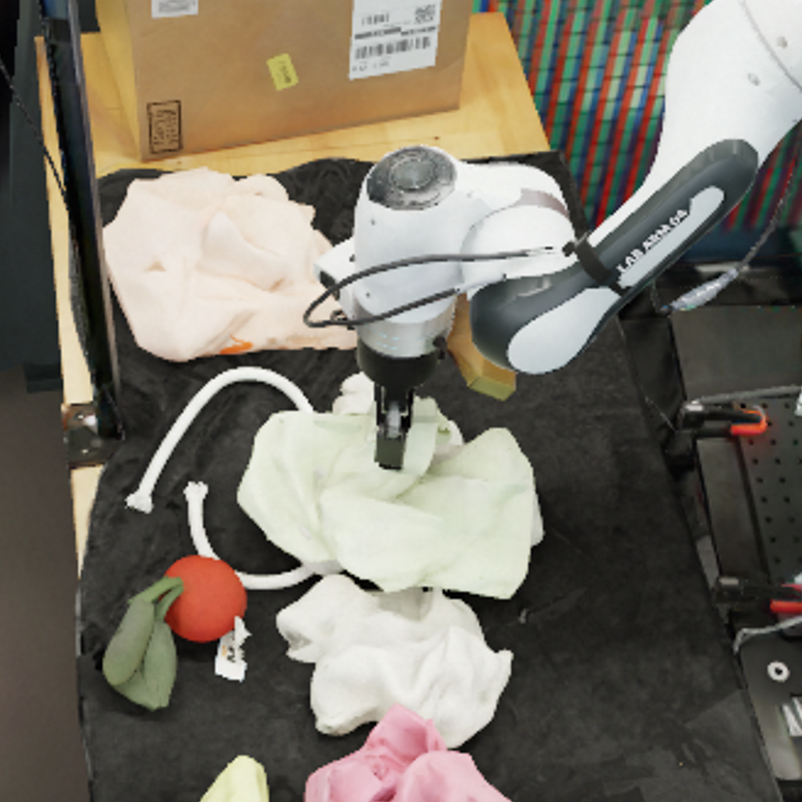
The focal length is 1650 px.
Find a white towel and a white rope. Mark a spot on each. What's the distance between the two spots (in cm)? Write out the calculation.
White towel: at (414, 624), depth ≈ 150.3 cm
White rope: at (140, 495), depth ≈ 159.3 cm
Gap across the image ≈ 29.0 cm
Depth gap = 159.3 − 150.3 = 9.0 cm
Distance = √(gap across the image² + depth gap²) = √(29.0² + 9.0²) = 30.4 cm
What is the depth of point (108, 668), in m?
1.443
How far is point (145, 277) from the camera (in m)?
1.721
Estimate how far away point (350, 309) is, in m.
1.393
